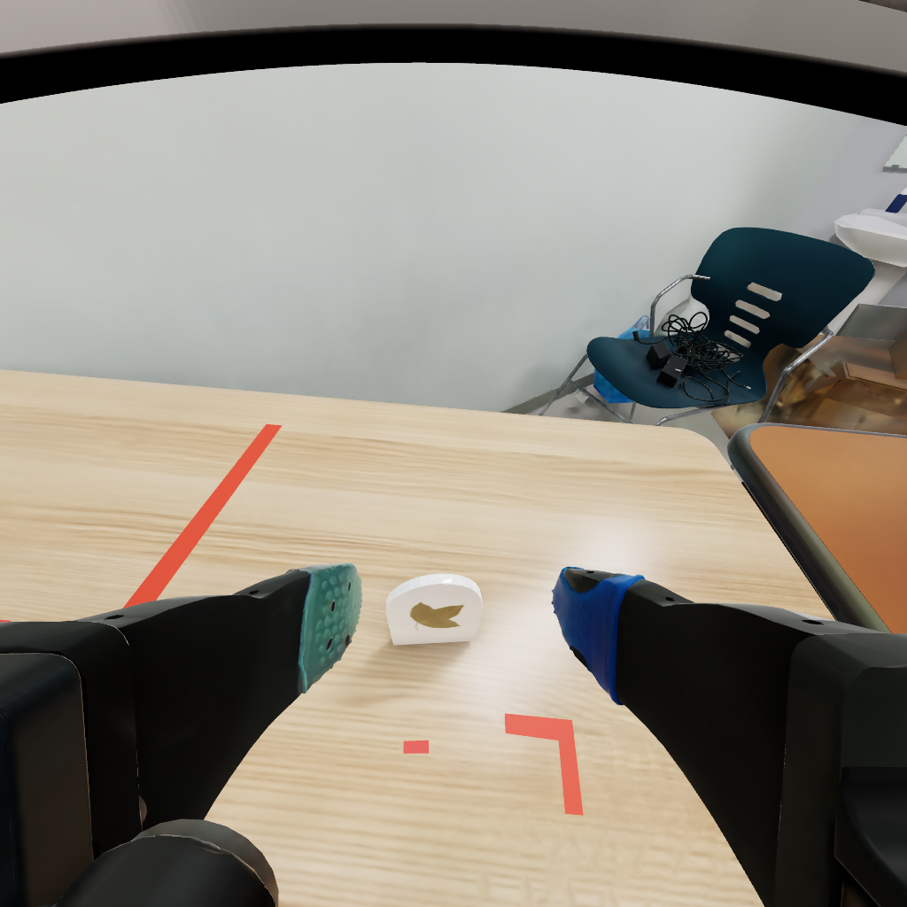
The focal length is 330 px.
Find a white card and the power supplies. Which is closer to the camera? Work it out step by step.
White card: at (449, 620), depth ≈ 21.7 cm
Power supplies: at (689, 356), depth ≈ 110.4 cm
Depths: 21.7 < 110.4
Answer: white card
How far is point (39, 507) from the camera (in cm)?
31.3
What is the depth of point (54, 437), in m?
0.378
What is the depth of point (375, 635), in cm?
24.6
